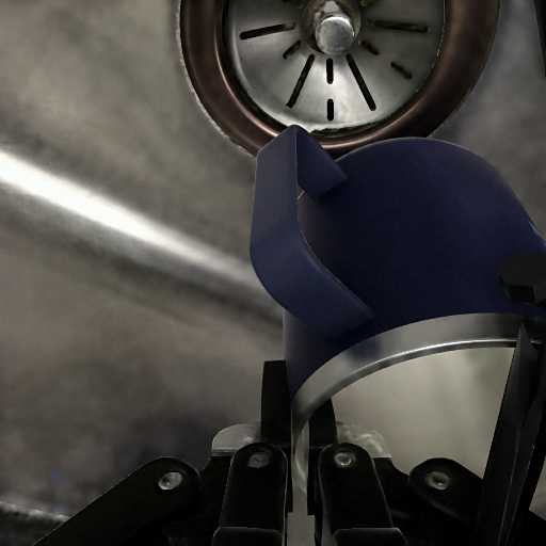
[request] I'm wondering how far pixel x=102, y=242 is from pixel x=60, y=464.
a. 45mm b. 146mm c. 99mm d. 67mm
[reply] c
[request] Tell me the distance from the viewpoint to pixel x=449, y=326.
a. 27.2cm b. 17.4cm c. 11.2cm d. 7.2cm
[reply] c
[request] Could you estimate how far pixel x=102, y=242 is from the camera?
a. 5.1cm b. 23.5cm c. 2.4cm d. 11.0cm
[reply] b
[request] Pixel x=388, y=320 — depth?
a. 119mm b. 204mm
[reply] a
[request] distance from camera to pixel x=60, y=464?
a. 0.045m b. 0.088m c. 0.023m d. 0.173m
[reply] d
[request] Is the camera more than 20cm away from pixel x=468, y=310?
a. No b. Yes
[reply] a
